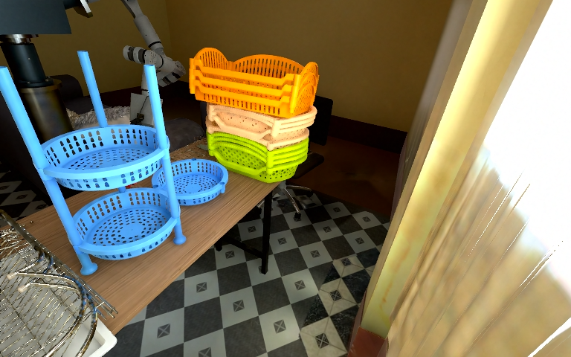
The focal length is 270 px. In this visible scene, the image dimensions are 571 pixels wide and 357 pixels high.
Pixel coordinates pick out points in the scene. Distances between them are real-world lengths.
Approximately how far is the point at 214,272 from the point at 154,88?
1.290 m

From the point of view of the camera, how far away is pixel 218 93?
101.2cm

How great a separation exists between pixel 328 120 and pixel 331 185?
739 mm

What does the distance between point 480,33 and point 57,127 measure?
134.1 centimetres

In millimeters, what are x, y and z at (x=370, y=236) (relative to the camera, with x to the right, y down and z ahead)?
(640, 439, 2006)

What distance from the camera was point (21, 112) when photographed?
50.6cm

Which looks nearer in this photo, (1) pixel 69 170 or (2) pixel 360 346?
(1) pixel 69 170

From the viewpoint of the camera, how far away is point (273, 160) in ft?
3.638

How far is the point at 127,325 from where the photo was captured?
51.98 inches

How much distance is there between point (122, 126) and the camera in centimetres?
78.7

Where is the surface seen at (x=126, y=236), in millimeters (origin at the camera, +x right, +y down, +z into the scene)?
(-482, 174, 807)

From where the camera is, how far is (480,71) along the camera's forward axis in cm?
59.4

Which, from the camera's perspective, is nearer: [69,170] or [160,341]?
[69,170]

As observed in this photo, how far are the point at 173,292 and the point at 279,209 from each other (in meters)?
0.993

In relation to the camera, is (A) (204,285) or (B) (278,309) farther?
(A) (204,285)

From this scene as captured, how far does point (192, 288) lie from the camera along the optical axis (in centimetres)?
152.3

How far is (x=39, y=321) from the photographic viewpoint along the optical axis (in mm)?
613
